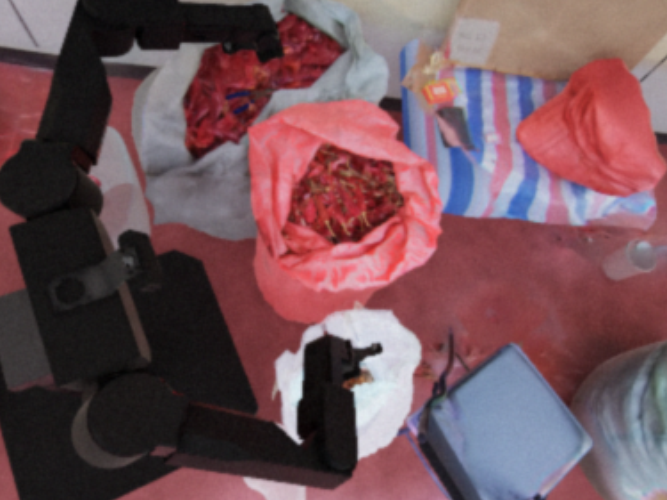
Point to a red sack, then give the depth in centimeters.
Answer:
(358, 139), 118.7 centimeters

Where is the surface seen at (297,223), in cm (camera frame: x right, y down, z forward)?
(-9.1, -7.0, 127.0)

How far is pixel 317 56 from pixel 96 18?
26.40 inches

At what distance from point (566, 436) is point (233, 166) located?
3.852ft

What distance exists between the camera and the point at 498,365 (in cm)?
132.5

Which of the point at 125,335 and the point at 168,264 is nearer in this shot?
the point at 125,335

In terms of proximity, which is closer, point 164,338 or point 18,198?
point 18,198

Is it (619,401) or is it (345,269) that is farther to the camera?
(619,401)

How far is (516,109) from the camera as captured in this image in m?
1.657

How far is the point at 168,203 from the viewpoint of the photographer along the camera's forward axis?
4.228 ft

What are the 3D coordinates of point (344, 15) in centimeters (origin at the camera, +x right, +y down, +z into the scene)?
(3.4, -67.1, 138.0)

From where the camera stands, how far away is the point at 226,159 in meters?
1.207

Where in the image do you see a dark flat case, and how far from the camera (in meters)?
(447,120), 1.577 meters

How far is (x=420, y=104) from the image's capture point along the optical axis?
1624 mm

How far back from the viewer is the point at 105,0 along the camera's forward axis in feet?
2.988

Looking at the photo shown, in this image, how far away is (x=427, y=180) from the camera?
123.4cm

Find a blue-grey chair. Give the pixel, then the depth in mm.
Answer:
[495, 436], 1265 mm

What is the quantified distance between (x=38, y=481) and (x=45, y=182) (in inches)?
34.83

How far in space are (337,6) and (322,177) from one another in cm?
51.3

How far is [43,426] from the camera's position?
1314 millimetres
